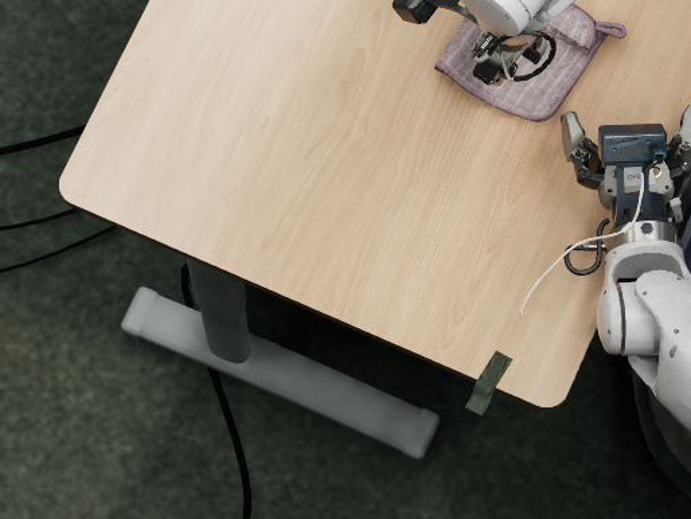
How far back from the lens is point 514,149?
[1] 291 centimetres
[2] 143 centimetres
[1] 291 centimetres
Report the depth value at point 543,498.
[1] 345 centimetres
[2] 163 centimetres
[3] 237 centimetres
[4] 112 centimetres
[1] 345 centimetres
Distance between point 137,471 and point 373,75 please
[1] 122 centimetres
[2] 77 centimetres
[2] 77 centimetres
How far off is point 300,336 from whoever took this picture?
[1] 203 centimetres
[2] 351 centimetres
[2] 351 centimetres
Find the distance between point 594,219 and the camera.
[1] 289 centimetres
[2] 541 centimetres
[1] 289 centimetres
